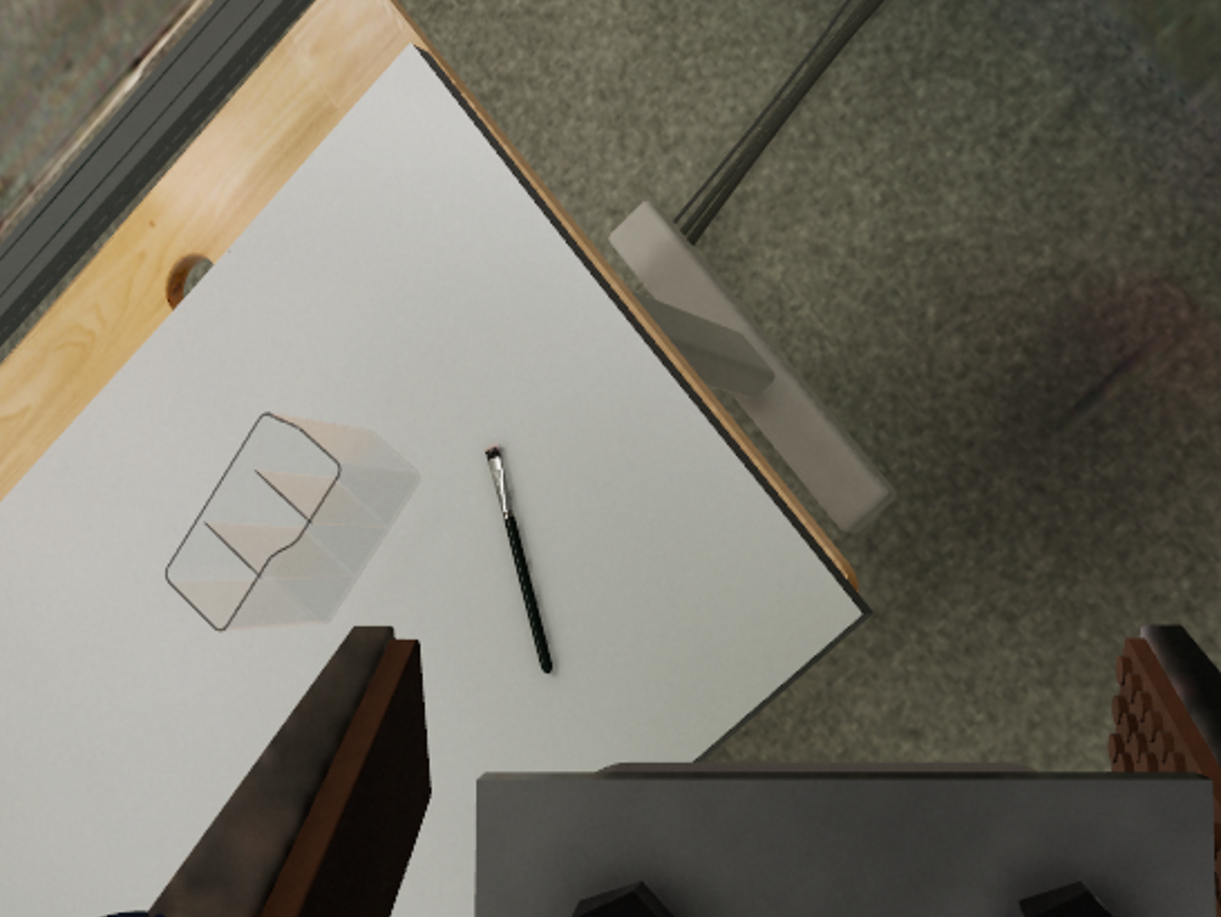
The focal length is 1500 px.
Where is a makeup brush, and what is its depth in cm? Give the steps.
Position in the image: (497, 473)
Edge pixels: (490, 445), (547, 672)
Apparent size = √((547 − 490)² + (672 − 445)²) = 234 px
Physical size ≈ 15.0 cm
Distance from the camera = focal length × physical size ÷ apparent size = 1500 × 15.0 ÷ 234 = 96.2 cm
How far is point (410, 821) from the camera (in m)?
0.158
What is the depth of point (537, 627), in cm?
93.4
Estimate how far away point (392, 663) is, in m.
0.157
